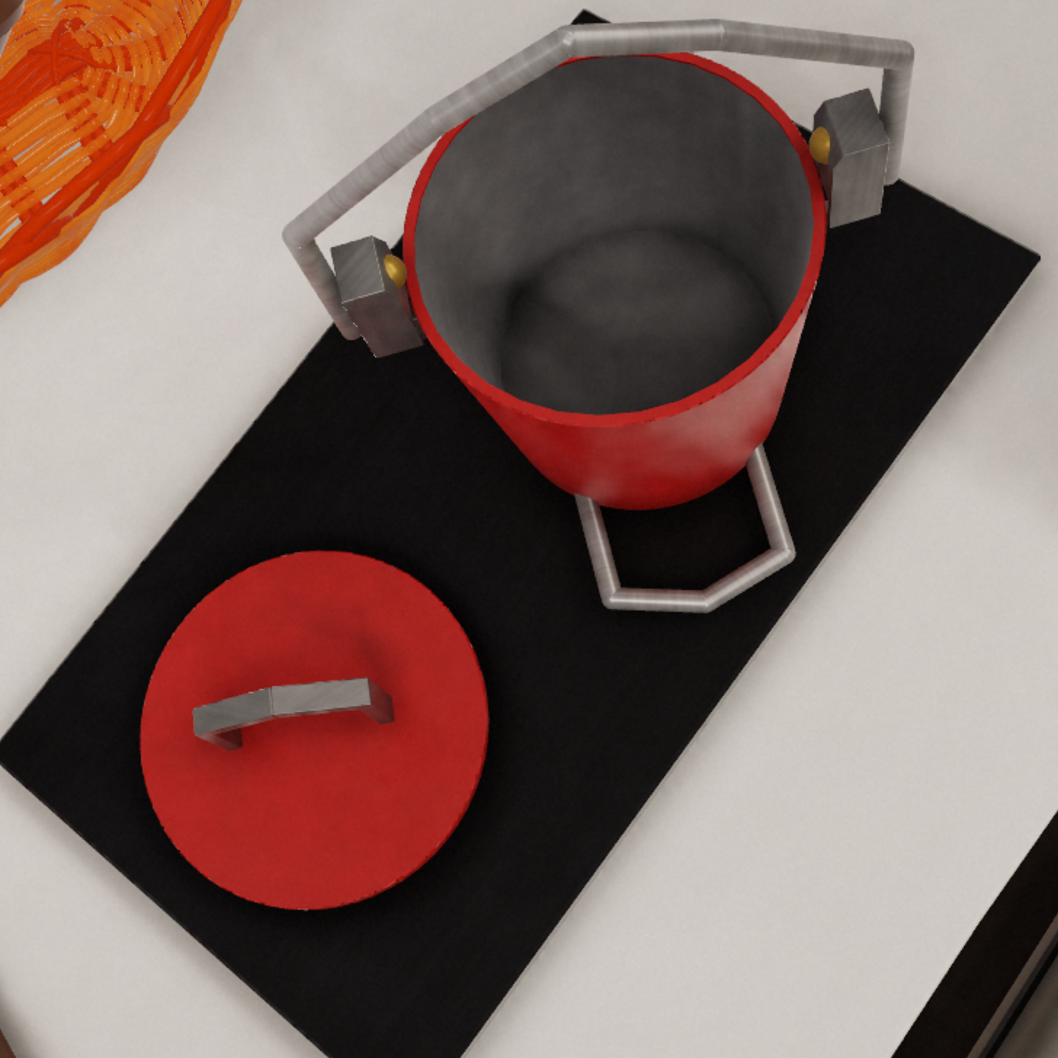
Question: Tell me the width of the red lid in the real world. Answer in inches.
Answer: 2.6in.

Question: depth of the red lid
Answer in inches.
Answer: 11.1in.

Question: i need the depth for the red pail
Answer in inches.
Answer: 11.4in.

